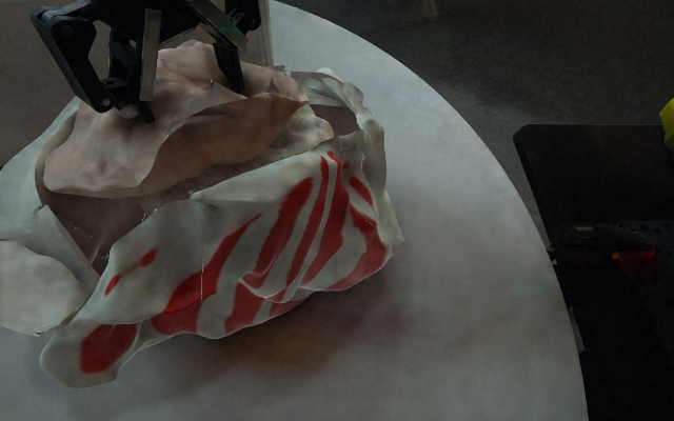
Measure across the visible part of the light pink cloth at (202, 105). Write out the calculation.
True size: about 18.8 cm
Opposite edges: (46, 160), (287, 76)
Size in pixels = sqrt((287 - 46)^2 + (160 - 76)^2) = 255 px
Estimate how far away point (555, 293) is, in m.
0.414
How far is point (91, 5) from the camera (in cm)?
25.3
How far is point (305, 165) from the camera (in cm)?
26.8
